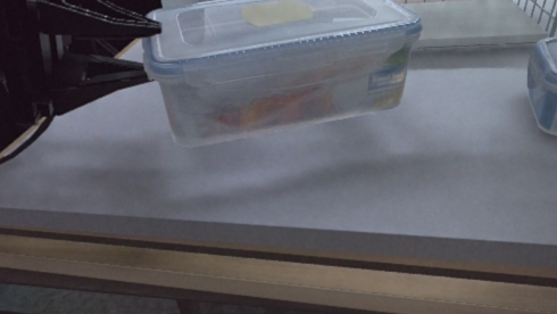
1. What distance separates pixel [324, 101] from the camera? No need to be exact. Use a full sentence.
The depth of pixel [324, 101] is 12in.
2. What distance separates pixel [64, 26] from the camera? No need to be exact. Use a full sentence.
The depth of pixel [64, 26] is 11in.
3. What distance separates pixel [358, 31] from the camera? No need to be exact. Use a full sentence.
The depth of pixel [358, 31] is 11in.
